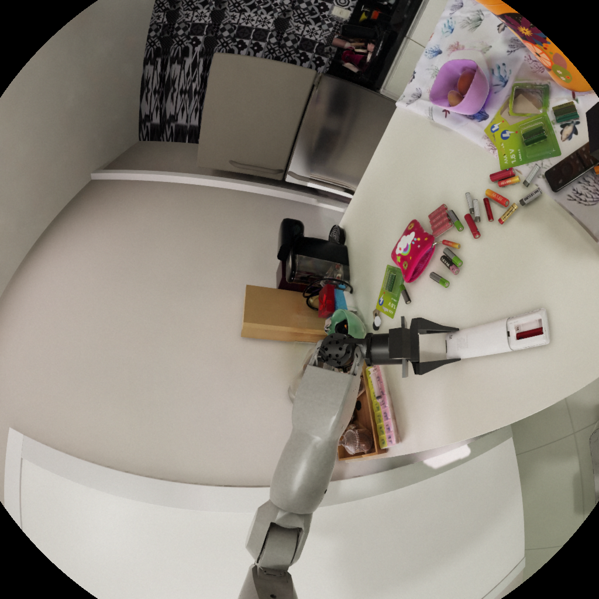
camera depth of the pink zip pouch located at x=415, y=248 = 18 in.
3D dist the pink zip pouch located at x=415, y=248 to the white remote located at x=458, y=348 = 9 in.
range delta pixel x=59, y=171 minus the white remote located at x=458, y=348 = 16 in.
farther of the coffee machine located at x=305, y=244 and pixel x=385, y=416 = The coffee machine located at x=305, y=244.
pixel x=288, y=247 depth from viewpoint = 32 in.
